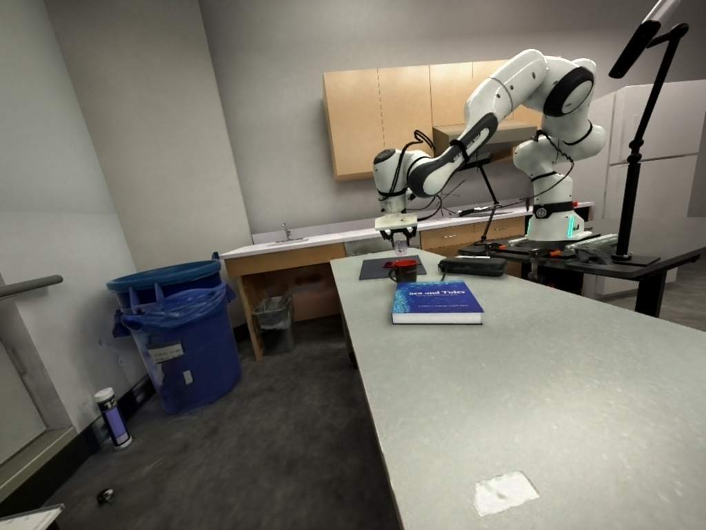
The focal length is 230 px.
Q1. How much distance separates the camera from the blue bin near (175, 304)?
A: 580 mm
B: 1807 mm
C: 847 mm
D: 1237 mm
A1. D: 1237 mm

Q2. How much distance separates the camera from the grey bin near (277, 313)?
A: 1771 mm
B: 1167 mm
A2. A: 1771 mm

Q3. How much distance separates the camera from the spot at (556, 338)?
A: 223 mm
B: 857 mm
C: 1679 mm
D: 437 mm
A3. D: 437 mm

Q4. How much distance separates the camera from the black zip case near (459, 266)?
A: 1503 mm
B: 879 mm
A4. B: 879 mm

Q5. How much distance separates the camera from the spot at (212, 245)?
A: 1140 mm
B: 1968 mm
A5. B: 1968 mm

